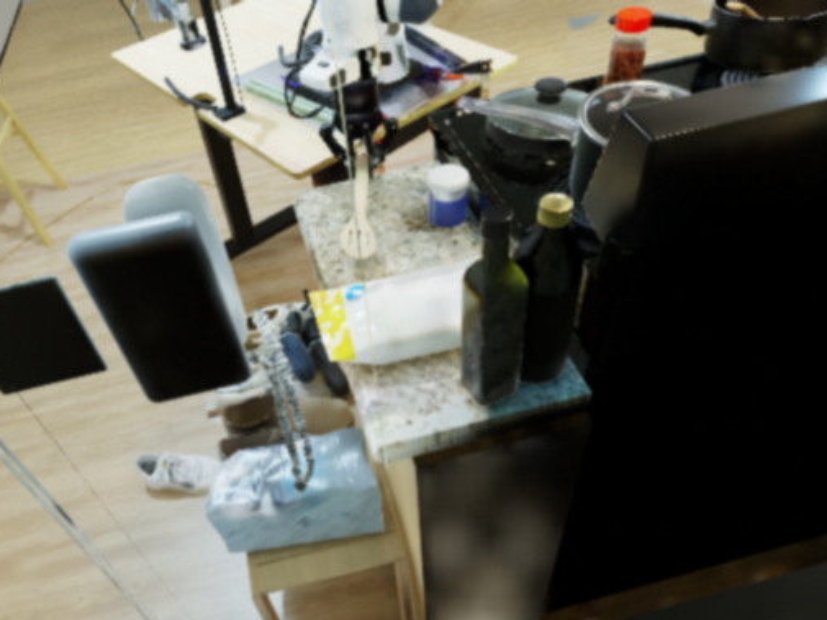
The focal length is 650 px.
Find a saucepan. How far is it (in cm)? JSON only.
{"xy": [590, 146], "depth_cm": 90.0}
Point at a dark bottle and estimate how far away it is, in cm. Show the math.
Pixel: (490, 306)
Endpoints: (461, 320), (525, 322)
Span in the image = sqrt((525 - 461)^2 + (322 - 320)^2) = 64 px
True span ≈ 7.1 cm
Depth = focal length * true span / span in the image = 650 * 7.1 / 64 = 72.1 cm
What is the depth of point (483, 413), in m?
0.824
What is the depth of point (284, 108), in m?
1.520
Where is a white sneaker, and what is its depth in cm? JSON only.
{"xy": [177, 473], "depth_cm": 176.2}
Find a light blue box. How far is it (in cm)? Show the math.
Pixel: (264, 517)
Endpoints: (206, 504), (376, 477)
Span in the image = sqrt((376 - 206)^2 + (504 - 477)^2) = 172 px
True span ≈ 27.9 cm
Depth = focal length * true span / span in the image = 650 * 27.9 / 172 = 105.4 cm
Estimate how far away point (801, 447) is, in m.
1.138
